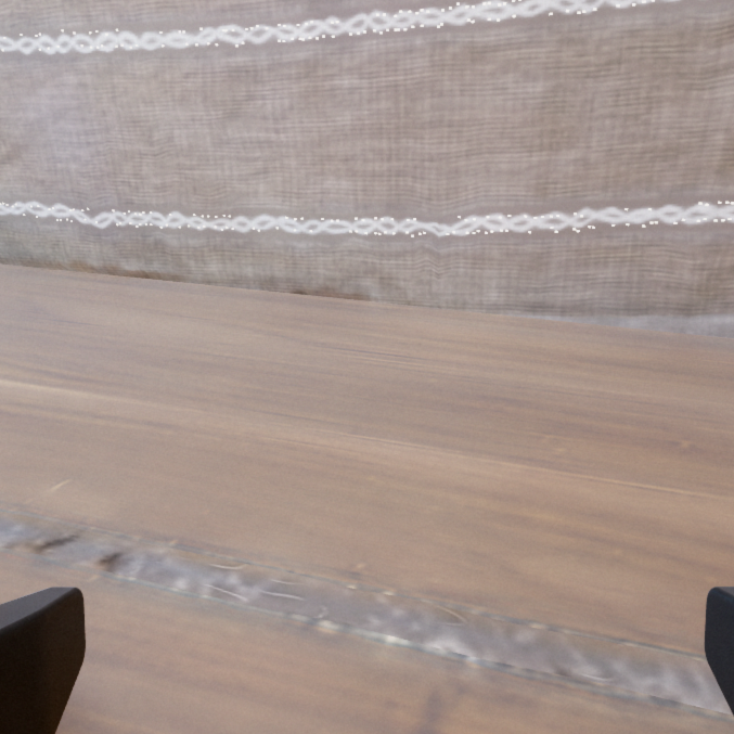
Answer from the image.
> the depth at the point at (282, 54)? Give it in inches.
It's roughly 17.4 in from the lens.
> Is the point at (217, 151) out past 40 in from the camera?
no
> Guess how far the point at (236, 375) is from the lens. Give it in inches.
Looks like 15.3 in.
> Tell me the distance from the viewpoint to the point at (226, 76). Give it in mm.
Estimated at 458 mm.
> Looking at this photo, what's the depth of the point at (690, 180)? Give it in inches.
Depth: 16.2 in.
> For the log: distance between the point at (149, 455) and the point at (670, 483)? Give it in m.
About 0.199 m apart.
